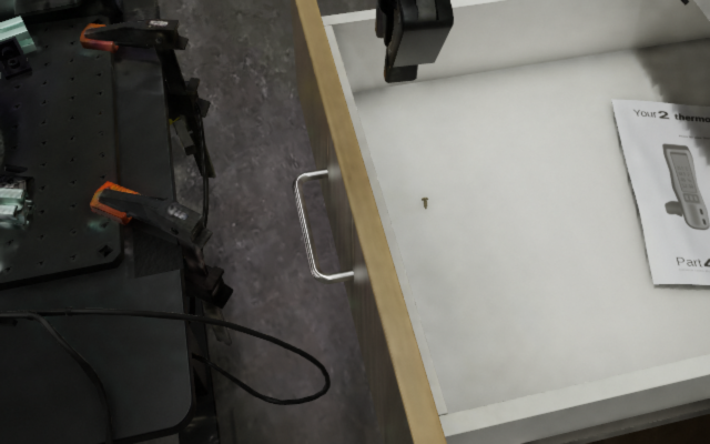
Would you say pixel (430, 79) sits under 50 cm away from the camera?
No
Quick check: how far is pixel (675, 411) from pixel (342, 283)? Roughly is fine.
90 cm
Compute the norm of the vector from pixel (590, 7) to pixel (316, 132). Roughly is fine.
approx 31 cm
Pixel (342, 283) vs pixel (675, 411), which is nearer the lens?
Pixel (675, 411) sits closer.
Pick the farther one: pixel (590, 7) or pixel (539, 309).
Pixel (590, 7), I'd say.
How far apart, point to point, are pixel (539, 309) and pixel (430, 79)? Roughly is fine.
They're about 28 cm apart.
